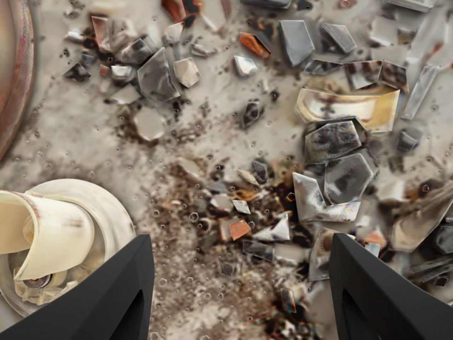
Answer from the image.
What is the Euclidean distance from the gripper fingertips to pixel column 215, row 84? Roughly is fine.
approx 14 cm
what is distance of pixel column 191, row 67 to the camera
Roughly is fine.
23 cm, roughly.
How much space is there between your fingertips and pixel column 307, row 55? Roughly is fine.
Pixel column 307, row 55 is 15 cm away.
Relative to the gripper, is pixel column 191, row 67 on the left?
Yep
